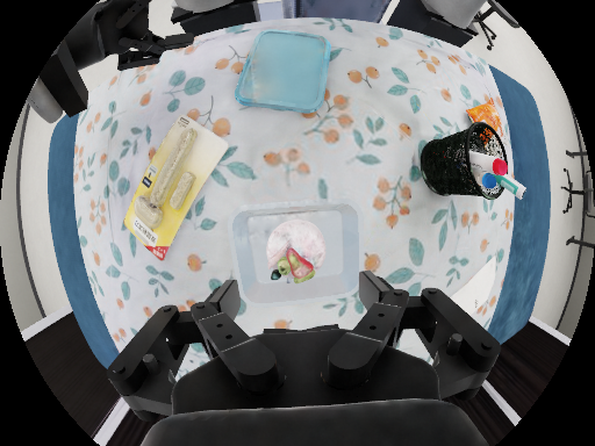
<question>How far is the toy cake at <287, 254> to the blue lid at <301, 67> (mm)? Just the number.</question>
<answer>243</answer>
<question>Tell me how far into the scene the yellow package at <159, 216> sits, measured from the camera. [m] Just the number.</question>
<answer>0.238</answer>
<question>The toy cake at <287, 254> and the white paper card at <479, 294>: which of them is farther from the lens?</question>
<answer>white paper card</answer>
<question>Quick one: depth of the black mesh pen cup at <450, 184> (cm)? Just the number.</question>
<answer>19.9</answer>
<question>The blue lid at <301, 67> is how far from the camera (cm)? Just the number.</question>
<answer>22.2</answer>
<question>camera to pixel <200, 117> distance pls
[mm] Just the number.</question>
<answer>232</answer>
